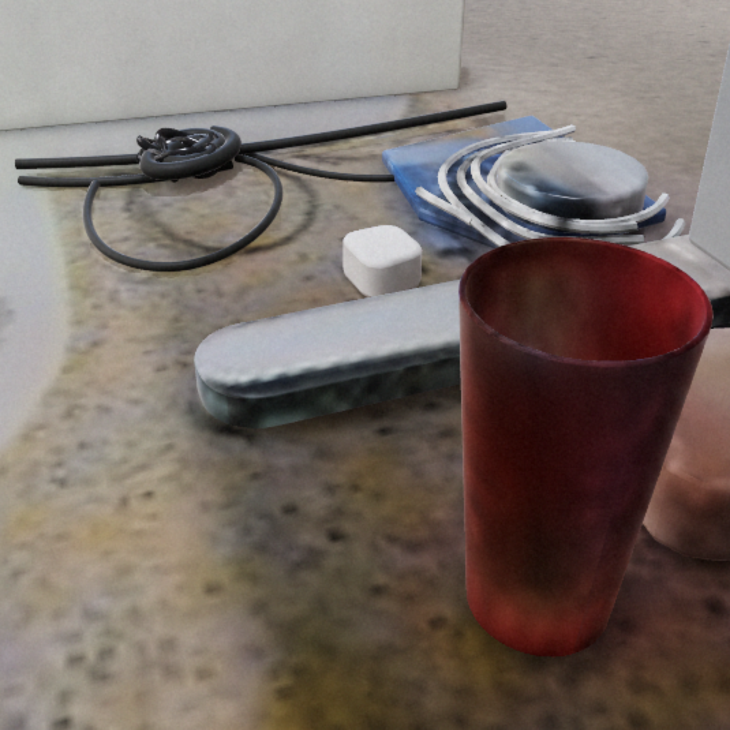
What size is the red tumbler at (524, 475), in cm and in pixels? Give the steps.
Real size ≈ 15.9 cm
Edge pixels: (475, 619), (607, 241)
Apparent size = √((607 - 475)² + (619 - 241)²) = 400 px
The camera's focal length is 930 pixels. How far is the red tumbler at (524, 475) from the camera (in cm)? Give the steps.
Distance = focal length · real size / apparent size = 930 · 15.9 / 400 = 37.0 cm
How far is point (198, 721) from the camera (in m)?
0.347
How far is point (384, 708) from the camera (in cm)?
34.9
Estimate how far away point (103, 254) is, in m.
0.660
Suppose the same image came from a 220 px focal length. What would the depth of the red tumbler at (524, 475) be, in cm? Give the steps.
Distance = focal length · real size / apparent size = 220 · 15.9 / 400 = 8.7 cm
